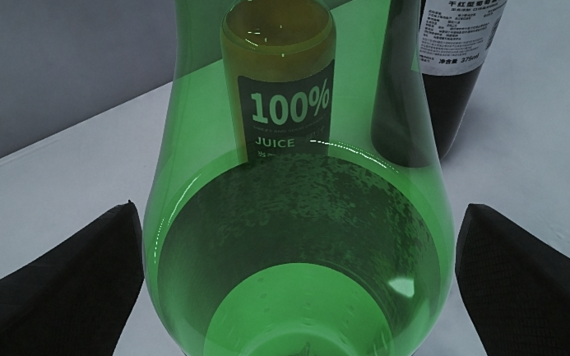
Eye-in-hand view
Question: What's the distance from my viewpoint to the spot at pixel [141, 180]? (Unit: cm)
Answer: 31.9

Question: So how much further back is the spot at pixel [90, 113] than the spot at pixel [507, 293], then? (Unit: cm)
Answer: 26.3

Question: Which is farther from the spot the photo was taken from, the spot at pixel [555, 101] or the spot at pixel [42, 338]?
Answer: spot at pixel [555, 101]

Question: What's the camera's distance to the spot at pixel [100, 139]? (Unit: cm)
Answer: 34.6

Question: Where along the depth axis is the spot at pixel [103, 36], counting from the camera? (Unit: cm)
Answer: 32.8

